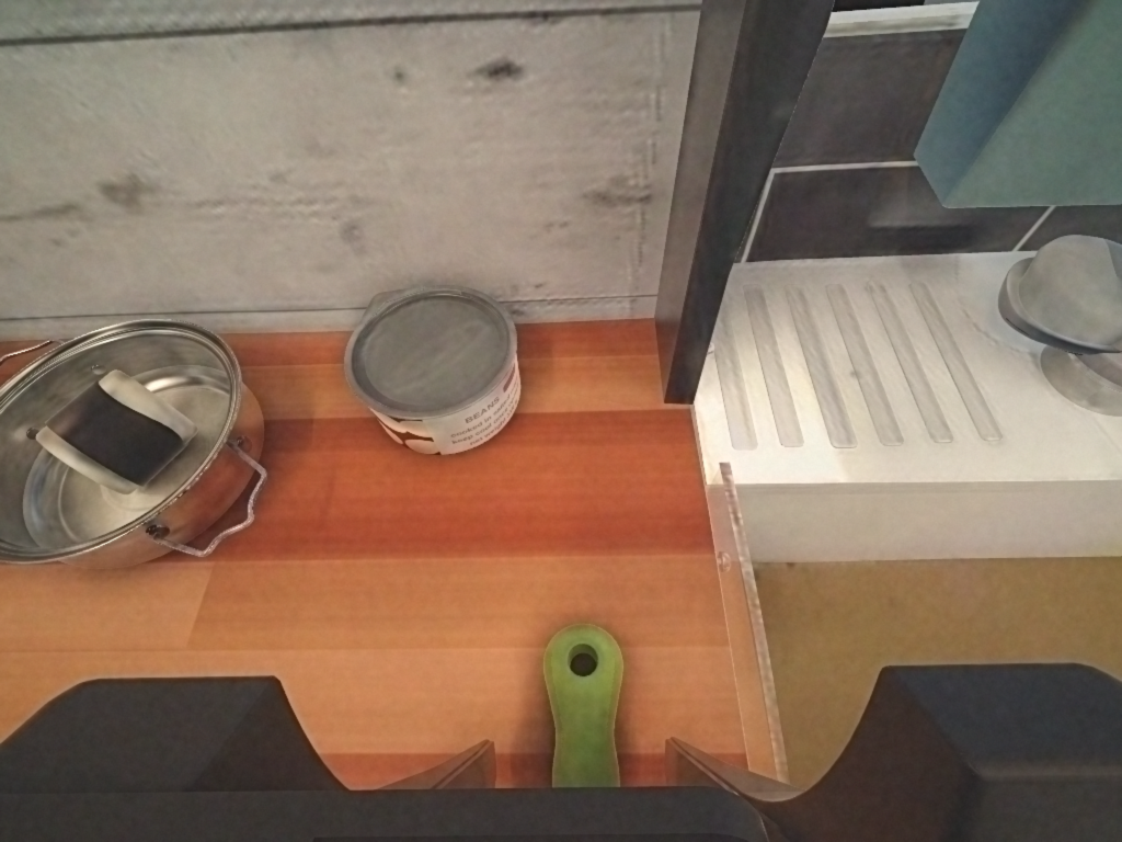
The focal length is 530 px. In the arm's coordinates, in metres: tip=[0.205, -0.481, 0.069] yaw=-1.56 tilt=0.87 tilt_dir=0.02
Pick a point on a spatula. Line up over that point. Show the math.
Spatula: at (592, 701)
Going straight down, the gripper lands at: (580, 752)
Error right in the picture ~ 0.004 m
Error up in the picture ~ 0.012 m
Picture right, in the arm's axes = (cos(yaw), sin(yaw)) = (cos(-1.56), sin(-1.56)) = (0.011, -1.000)
Picture up, in the arm's axes = (-sin(yaw), cos(yaw)) = (1.000, 0.011)
Move = error right * picture right + error up * picture up = 0.004 * (0.011, -1.000) + 0.012 * (1.000, 0.011) = (0.012, -0.004) m
Goal = tip + move = (0.205, -0.481) + (0.012, -0.004) = (0.217, -0.485) m
Distance to move = sqrt(0.012**2 + (-0.004)**2) = 0.013 m
Lined up already (within 0.02 m)? 0.013 < 0.02, so yes
